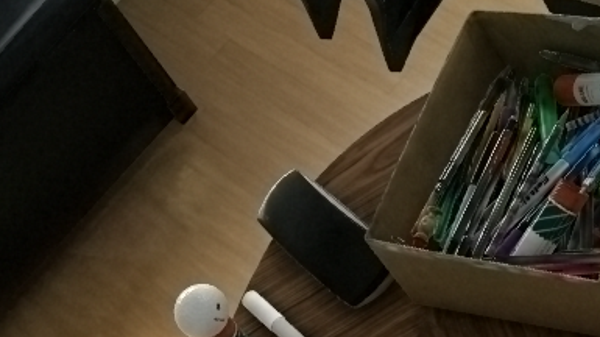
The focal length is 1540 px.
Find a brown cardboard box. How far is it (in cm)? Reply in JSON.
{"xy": [521, 298], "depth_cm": 118.0}
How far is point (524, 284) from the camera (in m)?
1.15
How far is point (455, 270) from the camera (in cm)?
117.8
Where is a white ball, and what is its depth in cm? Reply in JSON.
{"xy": [200, 312], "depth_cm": 118.2}
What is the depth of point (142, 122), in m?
2.81
